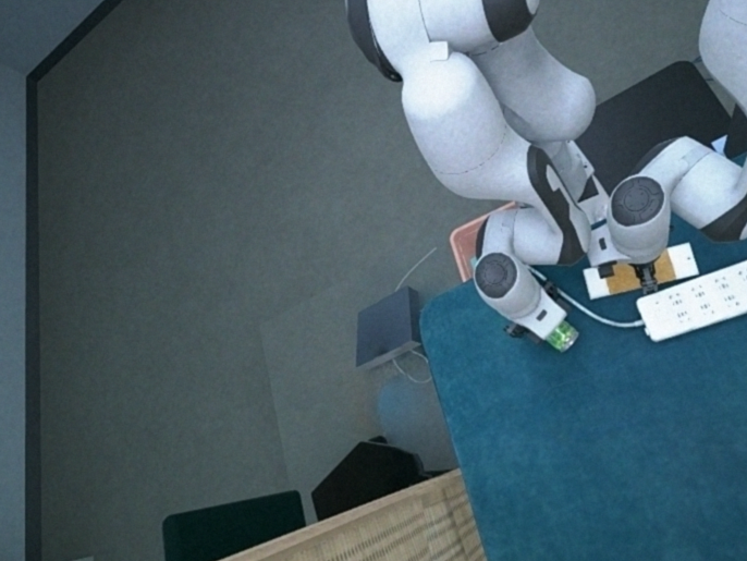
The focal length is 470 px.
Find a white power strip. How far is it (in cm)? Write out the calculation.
Position in the image: (678, 308)
Endpoints: (696, 277), (712, 323)
Size in the image = √((712 - 696)² + (323 - 277)²) = 49 px
Physical size ≈ 9.2 cm
Depth = focal length · physical size / size in the image = 470 · 9.2 / 49 = 88.2 cm
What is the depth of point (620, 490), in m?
0.920
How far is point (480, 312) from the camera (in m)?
1.122
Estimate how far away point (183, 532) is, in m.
1.083
